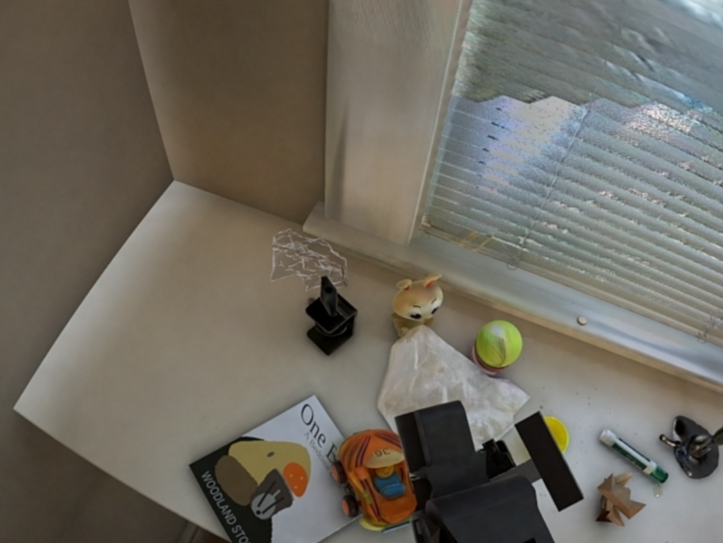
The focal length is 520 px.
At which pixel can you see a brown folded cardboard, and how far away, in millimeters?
(621, 502), 533 millimeters

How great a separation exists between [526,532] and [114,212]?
696 millimetres

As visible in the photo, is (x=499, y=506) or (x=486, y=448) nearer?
(x=499, y=506)

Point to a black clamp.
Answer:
(324, 336)

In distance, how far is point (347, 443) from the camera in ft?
1.87

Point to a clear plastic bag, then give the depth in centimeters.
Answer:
[315,255], 66.8 centimeters

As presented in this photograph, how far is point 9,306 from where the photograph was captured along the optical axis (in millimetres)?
554

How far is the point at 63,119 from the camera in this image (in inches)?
21.56

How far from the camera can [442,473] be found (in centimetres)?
35.4

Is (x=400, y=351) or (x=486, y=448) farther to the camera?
(x=400, y=351)

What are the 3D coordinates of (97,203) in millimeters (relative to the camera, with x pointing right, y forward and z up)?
(-381, 675, 98)

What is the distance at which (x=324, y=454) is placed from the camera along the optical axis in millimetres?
601

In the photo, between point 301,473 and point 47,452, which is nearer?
point 301,473

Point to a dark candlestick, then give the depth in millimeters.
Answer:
(690, 456), 616 millimeters

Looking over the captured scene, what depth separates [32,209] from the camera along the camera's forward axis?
1.801ft

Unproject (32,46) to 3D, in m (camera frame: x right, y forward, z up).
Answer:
(-0.363, 0.451, 0.248)

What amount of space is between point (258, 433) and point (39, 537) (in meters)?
0.53

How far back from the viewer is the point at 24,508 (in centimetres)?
66.2

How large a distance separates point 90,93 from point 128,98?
8.3 centimetres

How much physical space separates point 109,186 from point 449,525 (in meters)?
0.65

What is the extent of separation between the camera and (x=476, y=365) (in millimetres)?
669
